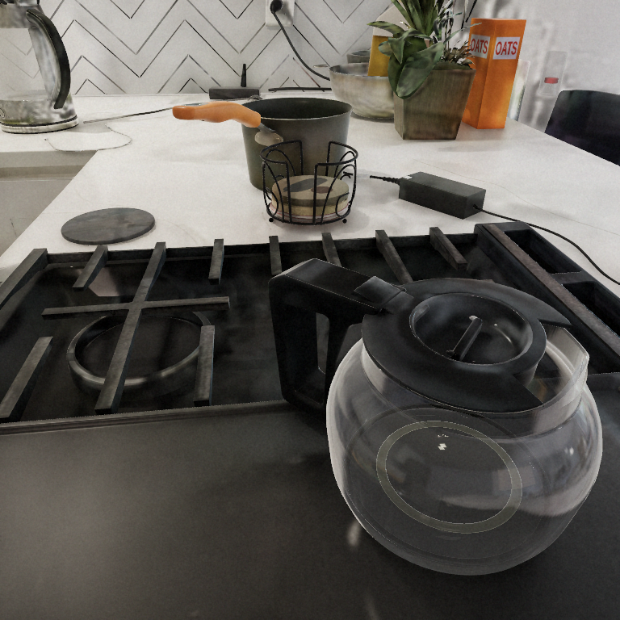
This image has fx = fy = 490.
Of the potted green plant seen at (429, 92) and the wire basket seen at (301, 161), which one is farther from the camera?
The potted green plant
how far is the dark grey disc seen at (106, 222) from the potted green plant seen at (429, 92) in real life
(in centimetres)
67.5 cm
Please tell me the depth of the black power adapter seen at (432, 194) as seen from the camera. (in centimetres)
66.9 cm
